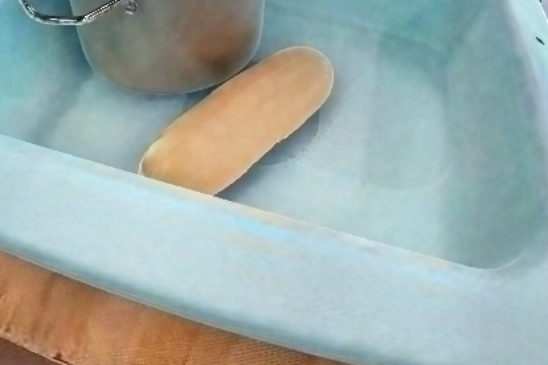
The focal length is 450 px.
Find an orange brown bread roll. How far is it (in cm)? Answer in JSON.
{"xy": [228, 147], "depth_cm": 15.4}
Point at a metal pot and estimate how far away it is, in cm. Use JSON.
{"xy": [170, 32], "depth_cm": 16.5}
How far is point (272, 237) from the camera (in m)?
0.10
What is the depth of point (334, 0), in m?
0.22
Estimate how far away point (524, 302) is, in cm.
8.6
